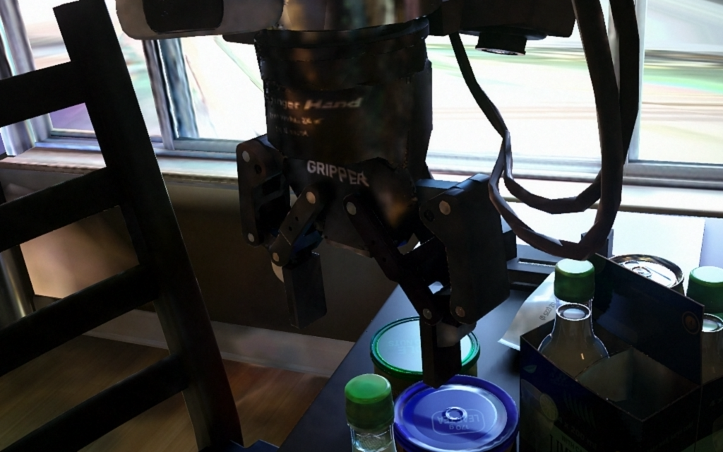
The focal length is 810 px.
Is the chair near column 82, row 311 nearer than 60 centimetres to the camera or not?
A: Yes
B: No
B
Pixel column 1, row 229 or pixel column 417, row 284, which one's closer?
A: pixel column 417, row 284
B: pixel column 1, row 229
A
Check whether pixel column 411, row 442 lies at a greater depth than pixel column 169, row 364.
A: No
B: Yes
A
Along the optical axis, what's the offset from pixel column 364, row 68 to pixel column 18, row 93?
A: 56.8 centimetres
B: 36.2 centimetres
A
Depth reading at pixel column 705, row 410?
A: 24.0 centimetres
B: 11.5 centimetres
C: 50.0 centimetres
C
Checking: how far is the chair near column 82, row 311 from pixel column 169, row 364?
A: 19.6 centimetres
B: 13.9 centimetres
B
